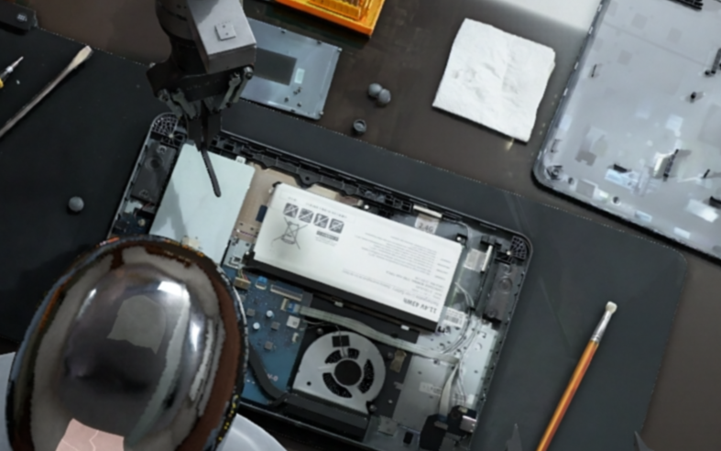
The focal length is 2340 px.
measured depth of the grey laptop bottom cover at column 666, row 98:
2.30m
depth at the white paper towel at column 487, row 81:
2.28m
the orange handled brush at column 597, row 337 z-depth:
2.18m
